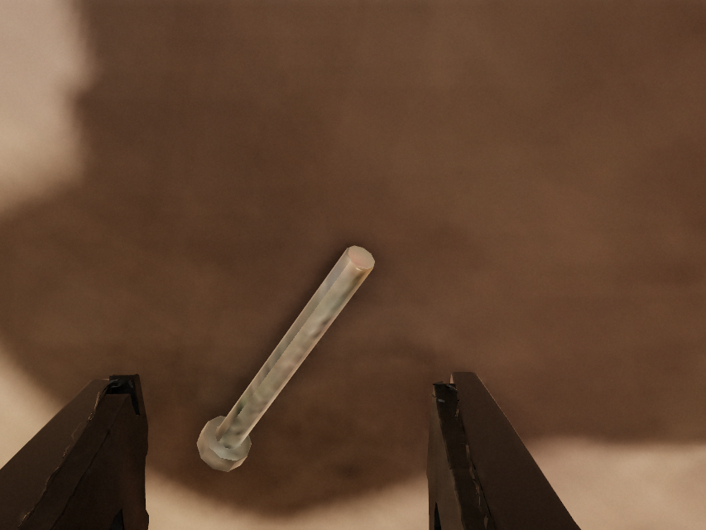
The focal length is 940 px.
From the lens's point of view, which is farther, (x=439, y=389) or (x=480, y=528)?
(x=439, y=389)

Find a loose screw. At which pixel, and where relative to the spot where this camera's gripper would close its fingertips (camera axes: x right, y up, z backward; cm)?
[215, 443], offset (-0.9, -0.5, -1.0)

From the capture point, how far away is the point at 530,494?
0.077m

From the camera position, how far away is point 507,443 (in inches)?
3.39

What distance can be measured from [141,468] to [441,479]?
35 mm

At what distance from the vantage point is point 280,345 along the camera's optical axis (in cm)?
10.6

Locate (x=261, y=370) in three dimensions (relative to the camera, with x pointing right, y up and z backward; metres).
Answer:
(-0.011, -0.012, -0.109)

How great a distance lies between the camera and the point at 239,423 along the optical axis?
0.369 ft

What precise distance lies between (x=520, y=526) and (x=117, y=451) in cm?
4.2

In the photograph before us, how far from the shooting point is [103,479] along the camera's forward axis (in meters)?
0.088

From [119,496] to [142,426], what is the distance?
1.2 cm

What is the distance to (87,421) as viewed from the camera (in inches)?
3.64

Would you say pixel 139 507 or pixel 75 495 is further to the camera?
pixel 139 507

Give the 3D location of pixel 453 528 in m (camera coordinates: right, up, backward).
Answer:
(0.008, -0.022, -0.079)

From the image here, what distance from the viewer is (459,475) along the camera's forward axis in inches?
3.13

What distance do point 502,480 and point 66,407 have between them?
0.148ft

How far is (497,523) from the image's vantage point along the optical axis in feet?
0.239
